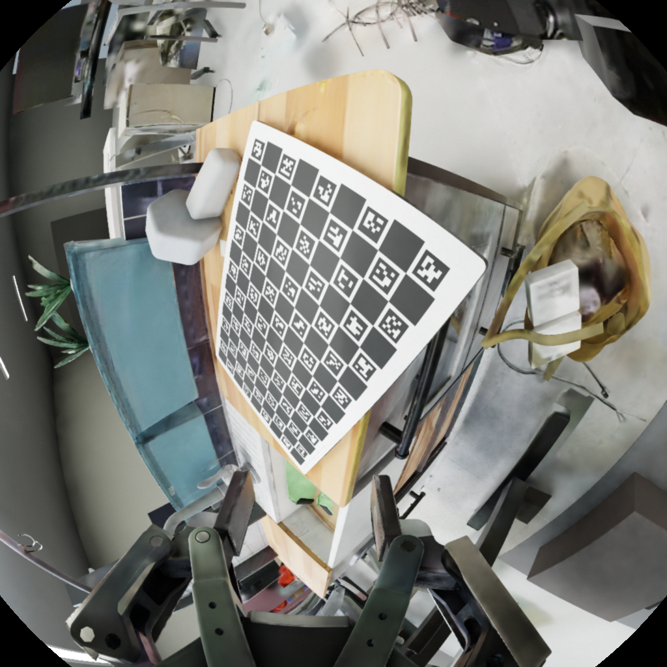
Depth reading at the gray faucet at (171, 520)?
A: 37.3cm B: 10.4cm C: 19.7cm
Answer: A
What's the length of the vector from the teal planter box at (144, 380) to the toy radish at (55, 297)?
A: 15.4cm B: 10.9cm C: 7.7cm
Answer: A
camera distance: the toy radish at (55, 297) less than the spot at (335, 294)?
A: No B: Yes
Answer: A
